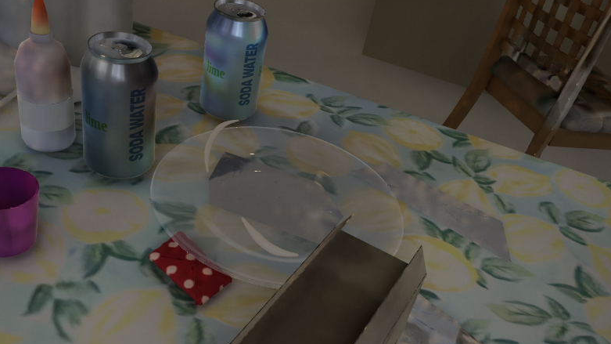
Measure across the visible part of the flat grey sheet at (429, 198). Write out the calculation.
Real span ≈ 16.5 cm
Edge pixels: (373, 166), (506, 242)
Span in pixels = sqrt((506 - 373)^2 + (242 - 166)^2) = 153 px
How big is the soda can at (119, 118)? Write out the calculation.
Real span ≈ 13.1 cm
Edge pixels: (119, 31), (119, 179)
Span in pixels = 179 - 31 = 148 px
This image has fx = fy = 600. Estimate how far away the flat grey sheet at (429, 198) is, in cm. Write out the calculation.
Distance from the camera = focal length * real span / span in pixels = 600 * 16.5 / 153 = 64.7 cm
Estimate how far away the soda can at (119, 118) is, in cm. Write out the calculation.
Distance from the camera = focal length * real span / span in pixels = 600 * 13.1 / 148 = 53.1 cm
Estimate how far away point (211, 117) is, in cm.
68.8
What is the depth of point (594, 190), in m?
0.734
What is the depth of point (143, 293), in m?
0.465
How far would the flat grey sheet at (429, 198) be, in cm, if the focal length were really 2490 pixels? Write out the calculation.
Distance from the camera = focal length * real span / span in pixels = 2490 * 16.5 / 153 = 268.5 cm
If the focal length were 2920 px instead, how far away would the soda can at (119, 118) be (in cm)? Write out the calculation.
Distance from the camera = focal length * real span / span in pixels = 2920 * 13.1 / 148 = 258.5 cm
